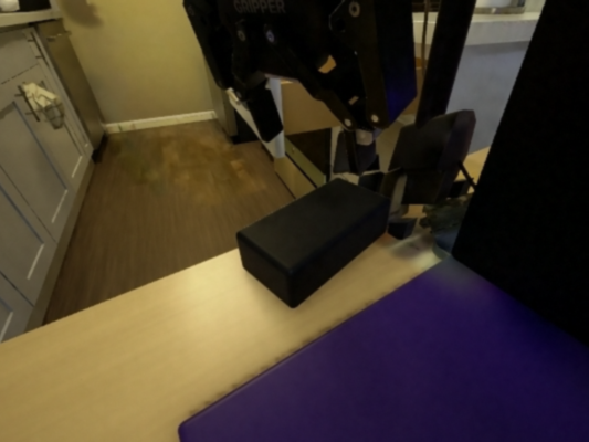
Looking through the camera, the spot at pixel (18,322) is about 94.9 cm away.
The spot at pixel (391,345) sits 19.1 cm from the camera.
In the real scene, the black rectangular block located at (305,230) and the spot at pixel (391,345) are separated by 11.3 cm, point to point.
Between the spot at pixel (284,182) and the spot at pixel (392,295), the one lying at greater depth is the spot at pixel (284,182).
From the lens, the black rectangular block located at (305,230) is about 25.3 cm away.
